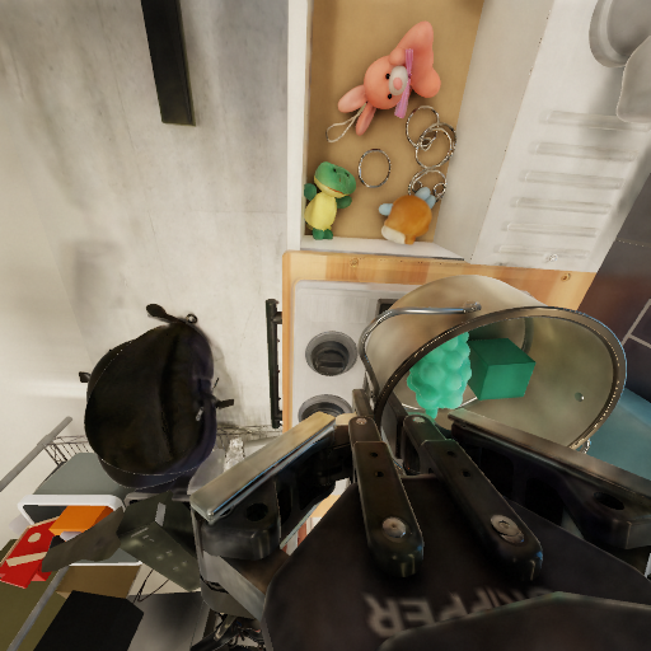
**I'm the arm. In my wrist camera, how far is the coral plush toy at (389,92) above or below where I'm pointing, in centimeters? Format: JSON Use signs: + is down.**
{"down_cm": -22.8}

**Work out how the tool tip must move in its own frame to touch the green plush toy at (318,212). I need it in centimeters. Format: JSON Count right and down and forward as positive.**
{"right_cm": -3.2, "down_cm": -13.6, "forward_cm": 13.0}

**Is the stove knob at (336,364) right of the gripper or left of it? Format: JSON**
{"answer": "left"}

